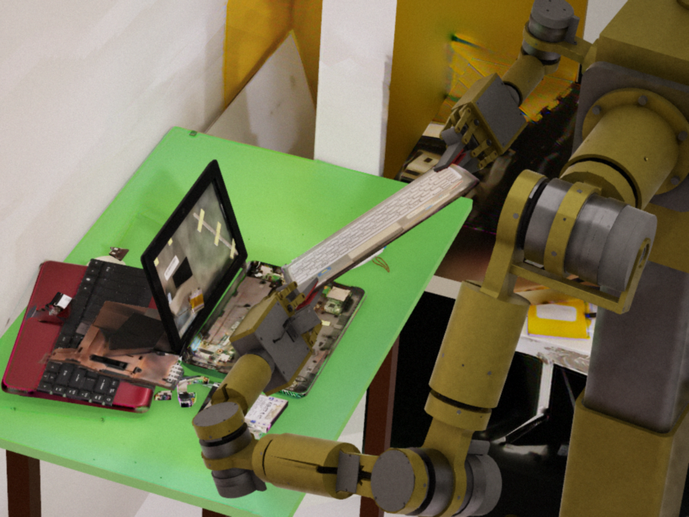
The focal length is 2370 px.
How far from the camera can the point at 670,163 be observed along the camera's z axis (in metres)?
2.75

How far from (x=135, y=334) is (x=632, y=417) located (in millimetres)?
702

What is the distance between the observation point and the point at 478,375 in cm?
265.3

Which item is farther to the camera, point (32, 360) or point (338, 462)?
point (32, 360)

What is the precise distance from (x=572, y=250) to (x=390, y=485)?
1.112ft

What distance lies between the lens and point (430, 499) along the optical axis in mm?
2668

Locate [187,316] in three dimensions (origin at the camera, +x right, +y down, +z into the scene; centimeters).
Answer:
(-22.3, 8.3, 335.6)

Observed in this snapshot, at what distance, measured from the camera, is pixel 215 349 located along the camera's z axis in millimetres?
3360

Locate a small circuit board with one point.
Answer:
(190, 399)

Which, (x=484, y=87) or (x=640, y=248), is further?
(x=484, y=87)

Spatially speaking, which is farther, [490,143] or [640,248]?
[490,143]

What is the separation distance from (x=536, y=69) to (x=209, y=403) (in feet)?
2.38

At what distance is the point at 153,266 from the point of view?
10.705ft

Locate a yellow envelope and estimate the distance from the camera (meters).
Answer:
[545,317], 3.883 meters

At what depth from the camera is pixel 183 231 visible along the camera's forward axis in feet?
11.00

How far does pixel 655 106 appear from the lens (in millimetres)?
2753

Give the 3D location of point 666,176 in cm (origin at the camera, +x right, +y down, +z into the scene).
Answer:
(37.5, -9.6, 275.5)

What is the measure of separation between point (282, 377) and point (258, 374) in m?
0.06

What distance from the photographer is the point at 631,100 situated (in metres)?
2.76
